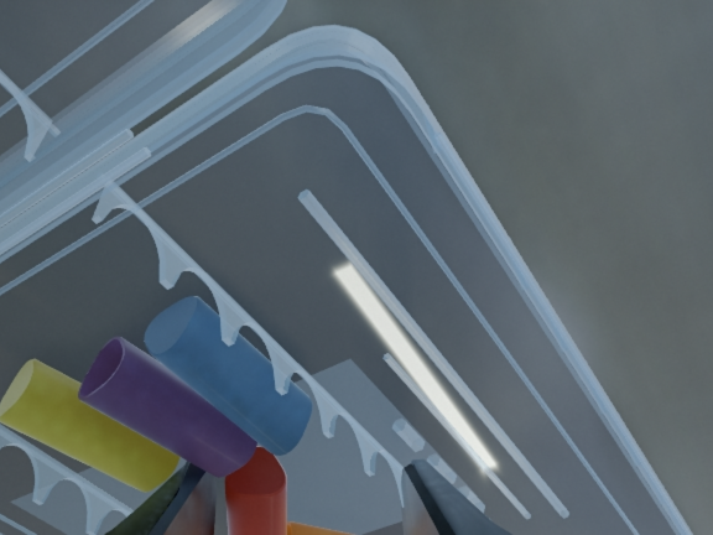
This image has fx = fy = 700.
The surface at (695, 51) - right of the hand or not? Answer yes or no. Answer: yes
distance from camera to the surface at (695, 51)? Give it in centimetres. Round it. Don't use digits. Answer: nine centimetres
